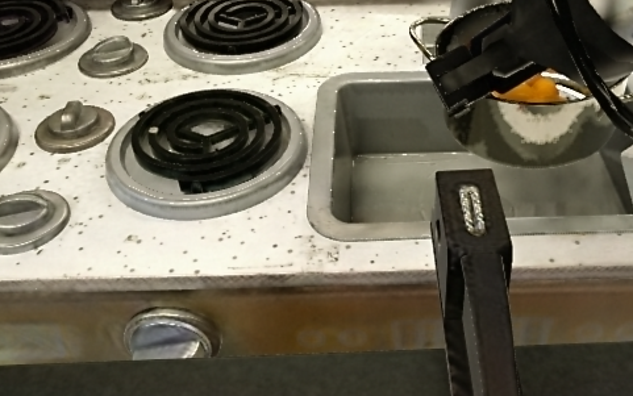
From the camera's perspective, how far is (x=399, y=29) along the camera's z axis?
0.65 m

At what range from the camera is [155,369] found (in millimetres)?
231

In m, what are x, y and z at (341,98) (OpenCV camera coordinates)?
(0.020, -0.078, 0.587)

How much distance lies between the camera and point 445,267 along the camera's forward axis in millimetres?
199

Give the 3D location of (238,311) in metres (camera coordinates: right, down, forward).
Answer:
(-0.045, 0.067, 0.473)

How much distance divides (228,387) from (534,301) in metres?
0.28

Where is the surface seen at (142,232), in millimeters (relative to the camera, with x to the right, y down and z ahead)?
(-104, 19, 479)

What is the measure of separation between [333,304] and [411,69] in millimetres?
223

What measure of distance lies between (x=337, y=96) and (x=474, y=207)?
14.98 inches

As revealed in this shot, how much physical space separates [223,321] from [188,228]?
0.198 ft

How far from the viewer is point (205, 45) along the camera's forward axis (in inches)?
24.29

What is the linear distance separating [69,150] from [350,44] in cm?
23.8

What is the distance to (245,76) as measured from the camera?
60.5 centimetres

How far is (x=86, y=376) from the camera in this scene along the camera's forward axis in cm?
23.1

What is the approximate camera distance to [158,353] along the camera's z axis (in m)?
0.47

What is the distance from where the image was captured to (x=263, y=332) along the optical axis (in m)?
0.48

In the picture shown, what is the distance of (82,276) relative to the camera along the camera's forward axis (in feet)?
1.50

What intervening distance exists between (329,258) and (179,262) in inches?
3.42
